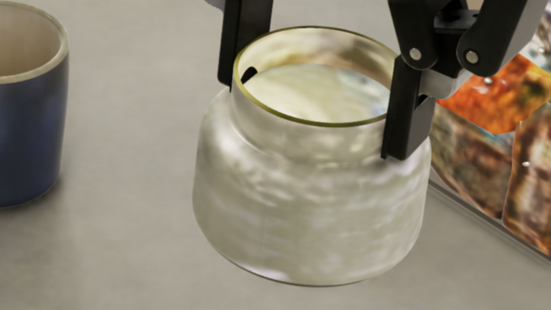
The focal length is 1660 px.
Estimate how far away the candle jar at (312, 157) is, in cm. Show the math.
True size ≈ 9.1 cm
Edges: (294, 286), (331, 27)
Size in the image = sqrt((331 - 294)^2 + (286 - 27)^2) = 262 px
Depth = focal length * true size / size in the image = 1660 * 9.1 / 262 = 57.7 cm
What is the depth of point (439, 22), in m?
0.508
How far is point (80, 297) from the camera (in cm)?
63.9
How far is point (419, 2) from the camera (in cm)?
49.7
